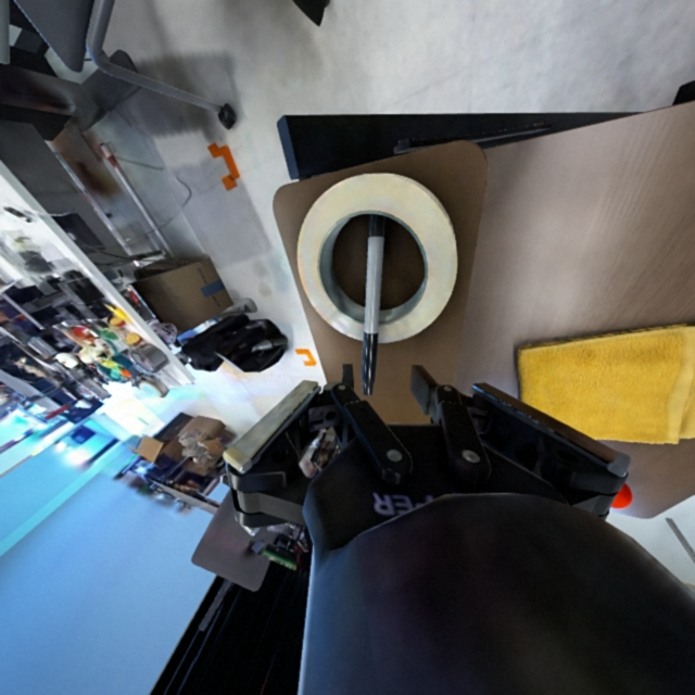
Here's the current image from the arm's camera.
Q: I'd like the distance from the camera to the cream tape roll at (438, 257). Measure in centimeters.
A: About 13.0 centimeters.
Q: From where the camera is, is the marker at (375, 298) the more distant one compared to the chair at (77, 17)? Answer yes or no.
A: No
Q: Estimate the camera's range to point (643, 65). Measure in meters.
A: Estimated at 0.518 meters.
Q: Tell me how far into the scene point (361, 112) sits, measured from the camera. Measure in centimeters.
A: Around 72.0 centimeters.
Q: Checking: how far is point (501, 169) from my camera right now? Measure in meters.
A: Around 0.206 meters.
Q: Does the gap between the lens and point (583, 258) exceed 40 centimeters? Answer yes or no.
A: No
